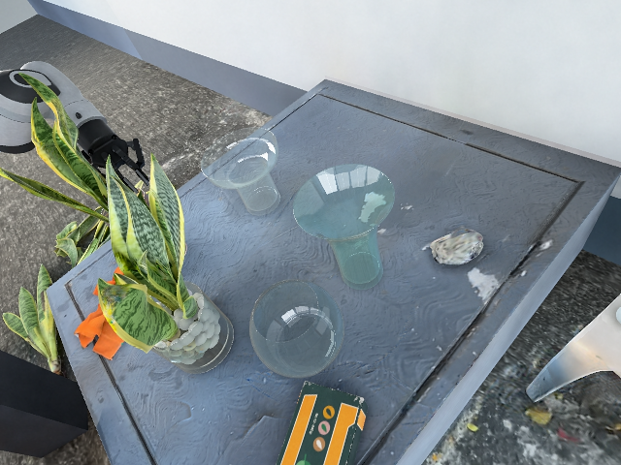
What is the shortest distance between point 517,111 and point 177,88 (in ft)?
6.86

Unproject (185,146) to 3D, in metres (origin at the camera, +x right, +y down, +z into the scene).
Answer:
(-0.633, -0.436, 1.862)

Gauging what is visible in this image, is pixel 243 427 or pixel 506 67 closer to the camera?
pixel 243 427

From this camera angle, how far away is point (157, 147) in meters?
1.93

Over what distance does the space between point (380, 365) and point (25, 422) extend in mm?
896

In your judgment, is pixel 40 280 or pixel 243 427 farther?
pixel 40 280

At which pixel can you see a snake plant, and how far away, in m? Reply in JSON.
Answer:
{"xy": [91, 182], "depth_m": 0.754}

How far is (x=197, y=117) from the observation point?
6.629ft

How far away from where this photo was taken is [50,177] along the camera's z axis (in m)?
2.04

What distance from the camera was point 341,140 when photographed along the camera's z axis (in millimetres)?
1062

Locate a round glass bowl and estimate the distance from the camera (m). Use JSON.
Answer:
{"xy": [292, 331], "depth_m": 0.716}

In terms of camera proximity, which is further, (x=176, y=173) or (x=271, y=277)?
(x=176, y=173)

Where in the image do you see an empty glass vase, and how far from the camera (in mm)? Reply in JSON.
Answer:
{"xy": [233, 161], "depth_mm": 917}

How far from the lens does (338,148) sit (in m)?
1.04

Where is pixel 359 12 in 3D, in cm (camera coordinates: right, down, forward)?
(13.3, -60.1, 99.8)

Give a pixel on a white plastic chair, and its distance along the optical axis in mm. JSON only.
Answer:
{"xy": [604, 332], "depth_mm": 512}

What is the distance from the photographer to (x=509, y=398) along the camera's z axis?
813 mm

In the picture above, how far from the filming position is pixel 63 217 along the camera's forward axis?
5.766ft

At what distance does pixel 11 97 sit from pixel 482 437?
117.0 cm

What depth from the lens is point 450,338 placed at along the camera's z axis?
0.64 metres

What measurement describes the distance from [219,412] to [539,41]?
36.81 inches
